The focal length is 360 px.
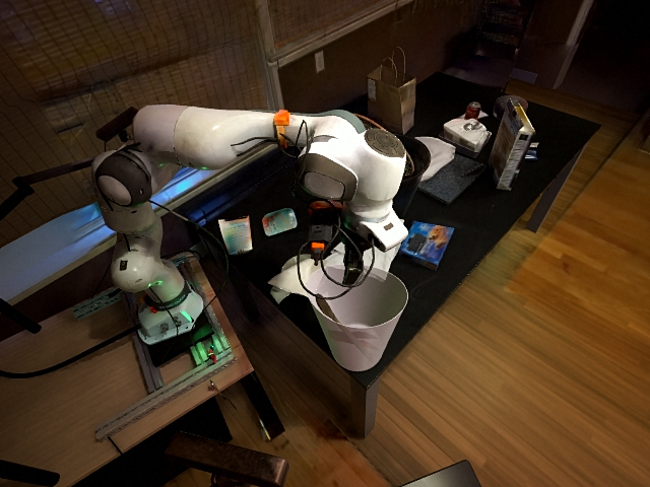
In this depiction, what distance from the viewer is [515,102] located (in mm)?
1866

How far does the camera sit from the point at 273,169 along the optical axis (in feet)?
7.390

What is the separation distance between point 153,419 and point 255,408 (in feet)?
2.300

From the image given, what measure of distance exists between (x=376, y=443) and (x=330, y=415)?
24.1cm

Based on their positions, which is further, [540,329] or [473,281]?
[473,281]

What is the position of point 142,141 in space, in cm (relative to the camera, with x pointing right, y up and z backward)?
(-32.7, 18.3, -65.3)

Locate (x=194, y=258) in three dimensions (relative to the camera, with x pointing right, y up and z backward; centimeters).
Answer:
(-52.2, -5.9, -145.7)

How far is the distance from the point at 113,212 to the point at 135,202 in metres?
0.163

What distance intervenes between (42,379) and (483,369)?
1838mm

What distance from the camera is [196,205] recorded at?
7.173ft

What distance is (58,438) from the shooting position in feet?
3.477

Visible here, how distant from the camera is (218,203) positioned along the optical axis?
2.100 metres

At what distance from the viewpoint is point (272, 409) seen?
5.562 feet

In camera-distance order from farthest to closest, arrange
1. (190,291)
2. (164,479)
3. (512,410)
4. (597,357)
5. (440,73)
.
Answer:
(440,73)
(597,357)
(512,410)
(164,479)
(190,291)

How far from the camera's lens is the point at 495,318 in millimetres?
1994

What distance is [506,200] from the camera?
1516 mm

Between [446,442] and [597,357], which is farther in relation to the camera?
[597,357]
